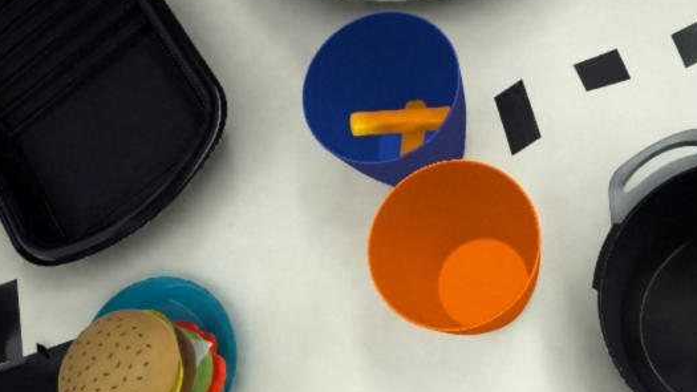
Prompt: I'm curious how wide the orange cup seen at [440, 265] is. Measure in cm.
Response: The true width of the orange cup seen at [440, 265] is 8.0 cm.

Prompt: Range to the toy hamburger seen at [144, 378] in cm?
Response: Relative to the camera, the toy hamburger seen at [144, 378] sits at a depth of 40.3 cm.

Prompt: Please determine how far apart the toy hamburger seen at [144, 378] and the toy french fry seen at [398, 125] are. Measure in cm.
Response: The actual distance between the toy hamburger seen at [144, 378] and the toy french fry seen at [398, 125] is close to 18.0 cm.

